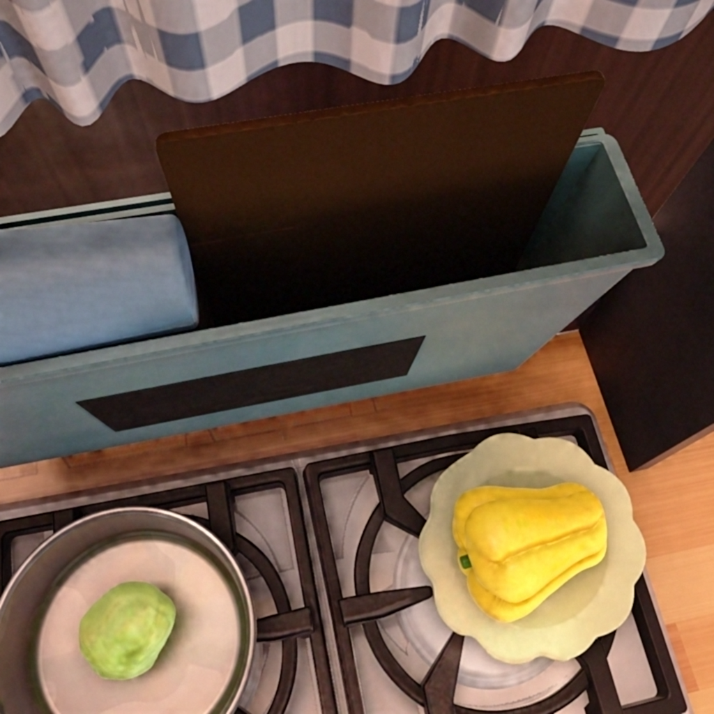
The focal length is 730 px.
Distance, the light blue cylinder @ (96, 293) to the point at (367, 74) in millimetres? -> roughly 85 mm
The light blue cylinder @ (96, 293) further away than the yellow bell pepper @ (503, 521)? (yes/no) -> No.
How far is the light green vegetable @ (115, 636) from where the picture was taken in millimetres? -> 259 mm.
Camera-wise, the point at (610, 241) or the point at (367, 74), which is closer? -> Closer: the point at (367, 74)
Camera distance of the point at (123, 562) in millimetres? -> Roughly 299 mm.
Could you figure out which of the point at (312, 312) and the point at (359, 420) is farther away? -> Farther: the point at (359, 420)
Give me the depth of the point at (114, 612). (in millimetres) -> Roughly 263 mm from the viewpoint.
